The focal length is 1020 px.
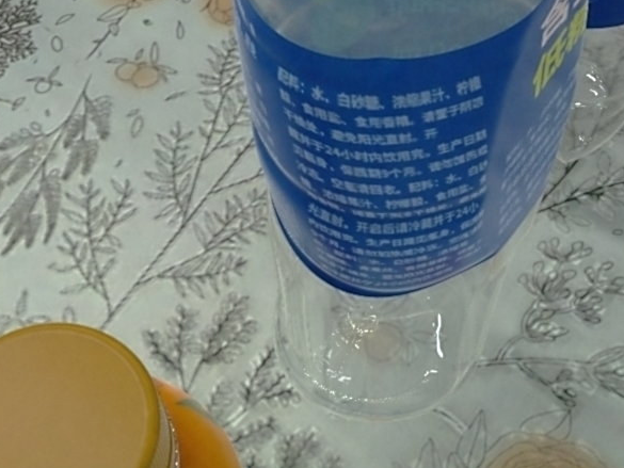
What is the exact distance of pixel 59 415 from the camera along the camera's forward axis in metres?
0.17

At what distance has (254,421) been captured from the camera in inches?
11.56

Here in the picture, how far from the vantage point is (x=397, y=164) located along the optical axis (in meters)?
0.17

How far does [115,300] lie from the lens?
1.031 feet

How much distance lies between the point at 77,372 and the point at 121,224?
15.9 centimetres

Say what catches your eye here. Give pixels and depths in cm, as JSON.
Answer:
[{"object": "clear plastic bottle", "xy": [405, 5], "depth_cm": 15.3}]

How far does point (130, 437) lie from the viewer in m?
0.17

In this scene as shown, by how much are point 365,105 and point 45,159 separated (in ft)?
0.66

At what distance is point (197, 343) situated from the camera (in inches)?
12.07

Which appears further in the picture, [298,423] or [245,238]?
[245,238]

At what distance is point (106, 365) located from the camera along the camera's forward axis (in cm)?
17.5

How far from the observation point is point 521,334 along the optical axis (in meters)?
0.31

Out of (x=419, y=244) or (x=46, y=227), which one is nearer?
(x=419, y=244)

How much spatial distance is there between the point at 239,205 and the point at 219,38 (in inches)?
2.86

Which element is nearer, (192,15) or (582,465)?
(582,465)

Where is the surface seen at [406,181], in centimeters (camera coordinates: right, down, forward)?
(1.6, -0.9, 17.7)

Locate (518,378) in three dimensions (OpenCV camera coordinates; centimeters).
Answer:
(6.0, 4.3, 30.2)

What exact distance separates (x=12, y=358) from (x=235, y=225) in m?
0.16
